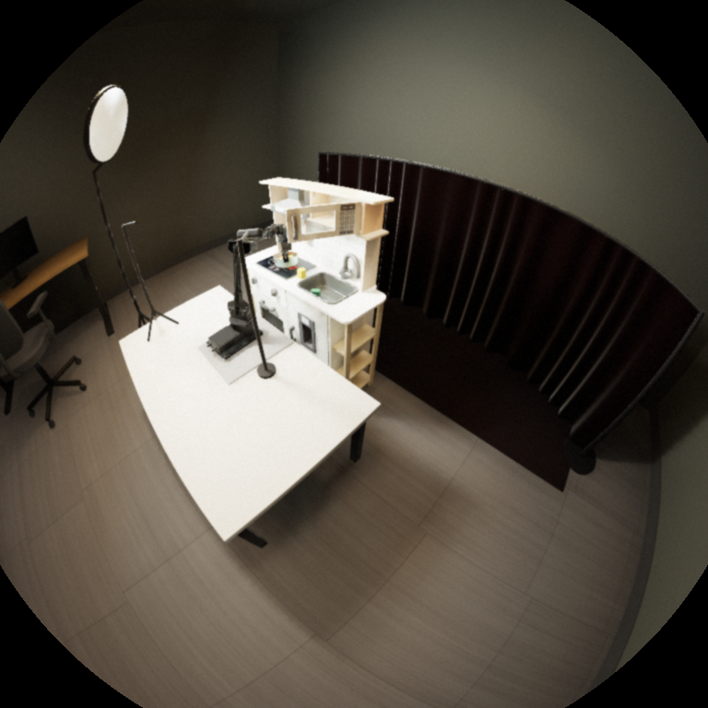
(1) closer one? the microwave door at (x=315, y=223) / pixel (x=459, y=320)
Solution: Looks like the microwave door at (x=315, y=223).
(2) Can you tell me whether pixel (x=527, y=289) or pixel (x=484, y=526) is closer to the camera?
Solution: The nearer one is pixel (x=484, y=526).
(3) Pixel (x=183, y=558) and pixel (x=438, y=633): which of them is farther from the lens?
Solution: Pixel (x=183, y=558) is more distant.
